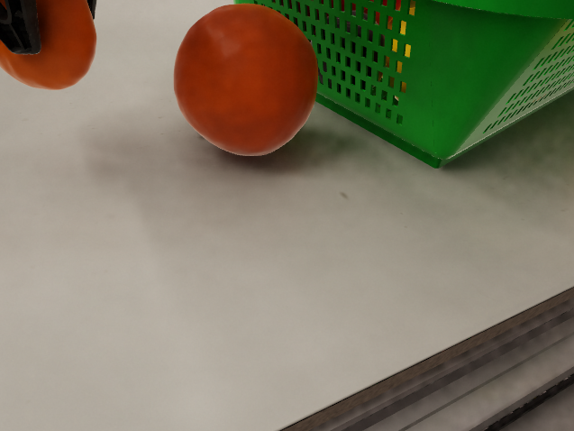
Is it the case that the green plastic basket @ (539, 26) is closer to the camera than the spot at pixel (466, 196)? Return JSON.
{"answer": true}
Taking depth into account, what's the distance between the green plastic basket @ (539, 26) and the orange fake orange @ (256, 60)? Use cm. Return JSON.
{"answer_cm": 11.8}
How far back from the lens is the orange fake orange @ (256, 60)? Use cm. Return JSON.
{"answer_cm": 18.4}
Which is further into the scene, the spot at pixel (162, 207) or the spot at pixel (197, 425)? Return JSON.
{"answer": "spot at pixel (162, 207)"}
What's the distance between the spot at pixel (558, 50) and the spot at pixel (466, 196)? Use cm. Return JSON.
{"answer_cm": 8.2}
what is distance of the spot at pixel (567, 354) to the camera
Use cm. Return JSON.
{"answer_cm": 16.9}
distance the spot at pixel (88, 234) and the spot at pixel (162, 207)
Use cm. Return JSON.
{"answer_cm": 3.3}
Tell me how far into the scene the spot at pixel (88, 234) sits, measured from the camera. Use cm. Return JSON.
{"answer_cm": 18.1}
